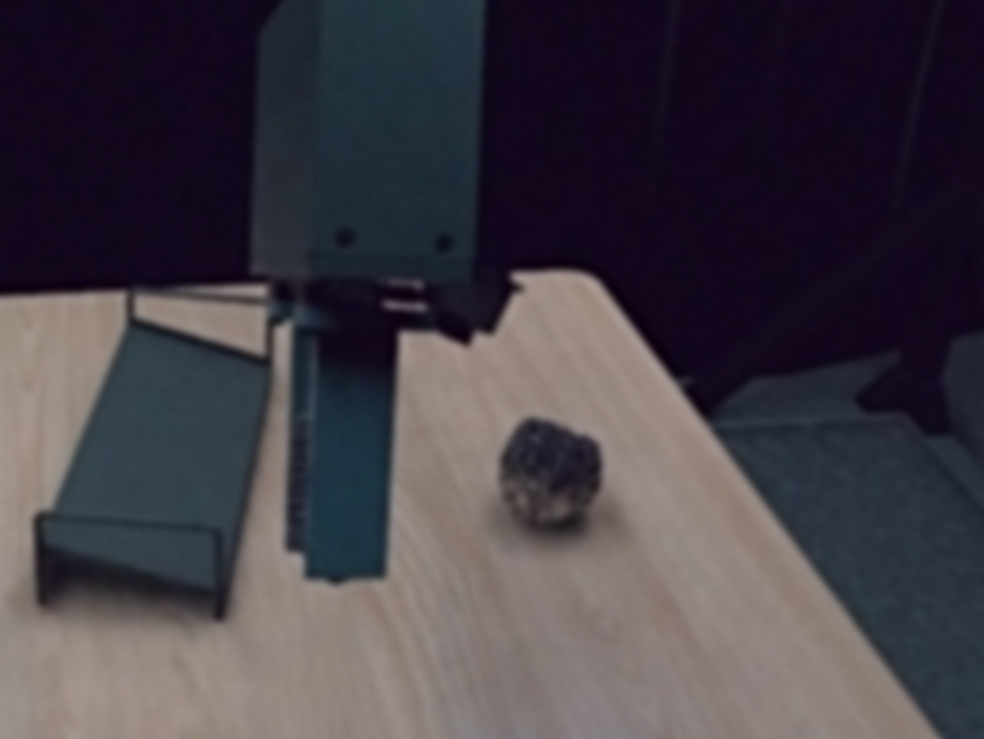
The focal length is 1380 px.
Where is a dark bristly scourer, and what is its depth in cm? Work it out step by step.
Pixel: (565, 479)
Endpoints: (499, 459), (598, 489)
Size in pixels = √((598 − 499)² + (489 − 459)²) = 103 px
True size ≈ 5.9 cm
Depth = focal length × true size ÷ size in pixels = 1380 × 5.9 ÷ 103 = 79.0 cm
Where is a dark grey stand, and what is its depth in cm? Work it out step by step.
Pixel: (162, 505)
Endpoints: (82, 437), (253, 472)
Size in pixels = √((253 − 82)² + (472 − 437)²) = 175 px
True size ≈ 9.7 cm
Depth = focal length × true size ÷ size in pixels = 1380 × 9.7 ÷ 175 = 76.5 cm
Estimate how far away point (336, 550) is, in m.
0.412
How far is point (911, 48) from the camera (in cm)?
206.3
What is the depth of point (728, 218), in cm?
209.2
